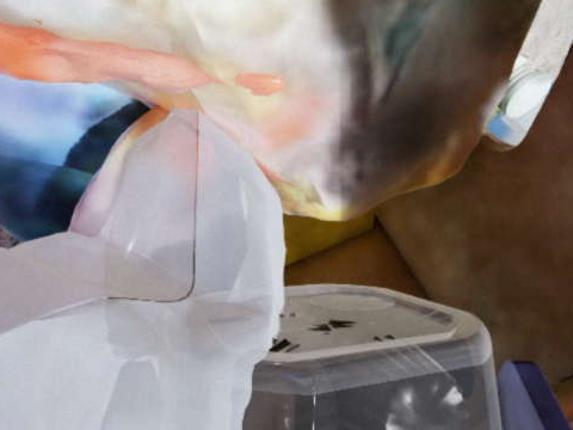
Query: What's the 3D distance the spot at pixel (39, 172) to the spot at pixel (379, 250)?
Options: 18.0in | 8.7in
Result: 8.7in
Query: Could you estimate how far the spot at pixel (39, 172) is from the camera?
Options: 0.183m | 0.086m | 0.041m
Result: 0.183m
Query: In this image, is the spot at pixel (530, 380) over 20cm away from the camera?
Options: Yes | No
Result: No
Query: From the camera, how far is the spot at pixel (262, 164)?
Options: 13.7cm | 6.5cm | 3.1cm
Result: 13.7cm
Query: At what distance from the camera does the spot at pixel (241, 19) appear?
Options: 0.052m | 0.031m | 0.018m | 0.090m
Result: 0.090m
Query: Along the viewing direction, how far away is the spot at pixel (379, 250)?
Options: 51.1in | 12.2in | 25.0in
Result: 12.2in
